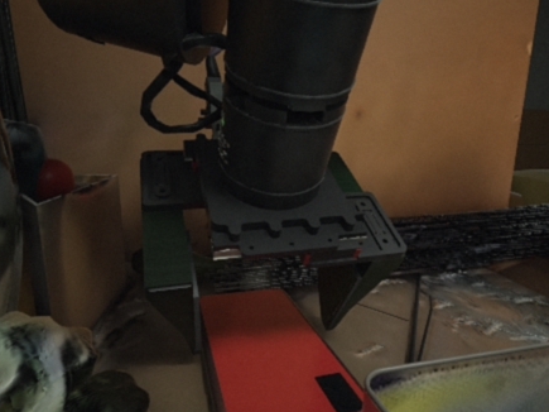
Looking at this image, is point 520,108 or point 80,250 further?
point 520,108

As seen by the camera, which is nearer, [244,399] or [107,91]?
[244,399]

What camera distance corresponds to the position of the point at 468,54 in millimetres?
439

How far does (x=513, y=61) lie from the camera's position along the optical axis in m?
0.446

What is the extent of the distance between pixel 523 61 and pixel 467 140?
4.17 inches

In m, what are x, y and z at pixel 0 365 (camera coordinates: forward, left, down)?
(0.149, 0.114, 0.067)

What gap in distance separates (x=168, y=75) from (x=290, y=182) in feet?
0.246

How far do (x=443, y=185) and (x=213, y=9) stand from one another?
0.391 metres

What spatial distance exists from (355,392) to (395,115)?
337mm

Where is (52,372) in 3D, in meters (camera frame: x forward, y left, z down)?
(0.157, 0.097, 0.073)

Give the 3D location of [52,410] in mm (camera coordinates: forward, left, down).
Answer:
(154, 96, 89)

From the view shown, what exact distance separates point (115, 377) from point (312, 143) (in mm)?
154

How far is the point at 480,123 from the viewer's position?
455 mm

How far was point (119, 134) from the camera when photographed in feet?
1.352

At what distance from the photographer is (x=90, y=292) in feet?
0.882

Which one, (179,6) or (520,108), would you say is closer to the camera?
(179,6)

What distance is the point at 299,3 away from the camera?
124 mm

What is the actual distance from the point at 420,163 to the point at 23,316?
42.3 centimetres

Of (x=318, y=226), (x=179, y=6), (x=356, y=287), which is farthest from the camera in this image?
(x=356, y=287)

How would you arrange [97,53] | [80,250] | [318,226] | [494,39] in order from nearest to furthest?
1. [318,226]
2. [80,250]
3. [97,53]
4. [494,39]

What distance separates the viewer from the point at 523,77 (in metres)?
0.451

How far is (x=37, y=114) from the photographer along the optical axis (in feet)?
1.309

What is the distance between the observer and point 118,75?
401 mm
